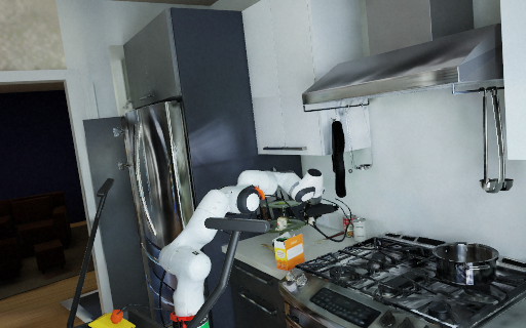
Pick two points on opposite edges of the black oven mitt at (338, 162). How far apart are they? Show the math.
Real size ≈ 37.6 cm
Edge pixels: (337, 121), (339, 197)
Size in pixels = √((339 − 337)² + (197 − 121)²) = 76 px
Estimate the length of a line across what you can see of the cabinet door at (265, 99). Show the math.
Real size ≈ 84.8 cm
Edge pixels: (255, 3), (271, 153)
Size in pixels = √((271 − 255)² + (153 − 3)²) = 151 px
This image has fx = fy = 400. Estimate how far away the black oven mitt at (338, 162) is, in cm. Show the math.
Distance from the camera = focal length × real size / size in pixels = 400 × 37.6 / 76 = 197.9 cm
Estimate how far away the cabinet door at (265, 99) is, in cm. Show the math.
Distance from the camera = focal length × real size / size in pixels = 400 × 84.8 / 151 = 224.6 cm
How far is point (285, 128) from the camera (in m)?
2.21
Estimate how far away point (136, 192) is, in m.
3.04
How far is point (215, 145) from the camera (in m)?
2.33
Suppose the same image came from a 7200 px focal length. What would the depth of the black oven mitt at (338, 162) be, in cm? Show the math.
Distance from the camera = focal length × real size / size in pixels = 7200 × 37.6 / 76 = 3562.1 cm
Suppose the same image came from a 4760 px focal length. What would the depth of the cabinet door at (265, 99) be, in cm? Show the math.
Distance from the camera = focal length × real size / size in pixels = 4760 × 84.8 / 151 = 2673.2 cm
